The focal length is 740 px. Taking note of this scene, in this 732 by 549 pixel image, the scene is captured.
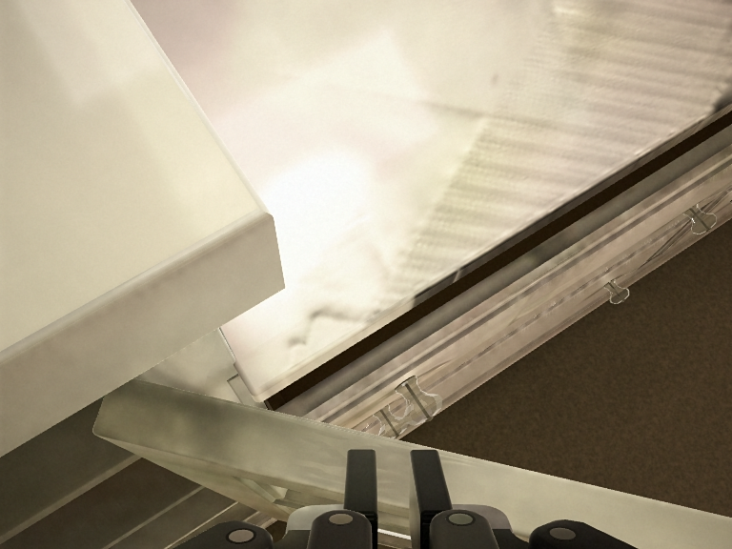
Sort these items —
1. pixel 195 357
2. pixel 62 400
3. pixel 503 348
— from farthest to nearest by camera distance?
pixel 503 348, pixel 195 357, pixel 62 400

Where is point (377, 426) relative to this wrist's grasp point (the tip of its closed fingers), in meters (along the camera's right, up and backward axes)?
(0.008, -0.134, -0.728)

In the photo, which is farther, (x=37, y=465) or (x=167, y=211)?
(x=37, y=465)

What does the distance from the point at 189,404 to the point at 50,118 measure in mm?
126

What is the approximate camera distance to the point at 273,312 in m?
0.408

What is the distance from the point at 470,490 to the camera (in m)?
0.278

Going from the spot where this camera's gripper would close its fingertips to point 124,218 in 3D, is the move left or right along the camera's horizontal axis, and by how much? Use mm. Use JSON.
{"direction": "left", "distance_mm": 71}

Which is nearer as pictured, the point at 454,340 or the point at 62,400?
the point at 62,400

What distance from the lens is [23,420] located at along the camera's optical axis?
0.218 metres

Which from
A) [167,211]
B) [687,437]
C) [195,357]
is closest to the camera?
[167,211]

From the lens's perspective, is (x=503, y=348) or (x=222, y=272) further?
(x=503, y=348)

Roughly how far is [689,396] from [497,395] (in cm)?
33.9

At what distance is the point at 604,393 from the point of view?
1281 mm

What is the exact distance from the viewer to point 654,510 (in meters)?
0.277

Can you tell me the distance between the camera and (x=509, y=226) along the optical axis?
432mm

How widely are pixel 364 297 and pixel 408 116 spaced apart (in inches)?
4.80

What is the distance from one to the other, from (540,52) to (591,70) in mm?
34

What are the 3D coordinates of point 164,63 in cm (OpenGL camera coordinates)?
(-5.9, 6.1, -21.4)

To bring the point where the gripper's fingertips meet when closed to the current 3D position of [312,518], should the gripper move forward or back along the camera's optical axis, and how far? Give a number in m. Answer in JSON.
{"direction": "back", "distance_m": 0.033}

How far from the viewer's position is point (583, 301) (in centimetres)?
111.6

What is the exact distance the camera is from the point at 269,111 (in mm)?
454

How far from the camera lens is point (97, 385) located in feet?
0.752

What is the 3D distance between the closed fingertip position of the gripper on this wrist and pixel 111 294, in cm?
8.8

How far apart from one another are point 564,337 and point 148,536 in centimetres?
76.3

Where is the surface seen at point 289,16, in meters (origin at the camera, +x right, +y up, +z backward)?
(-0.050, 0.168, -0.480)

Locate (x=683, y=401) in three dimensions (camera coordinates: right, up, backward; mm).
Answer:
(554, -222, -1281)

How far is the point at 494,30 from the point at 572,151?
99 millimetres
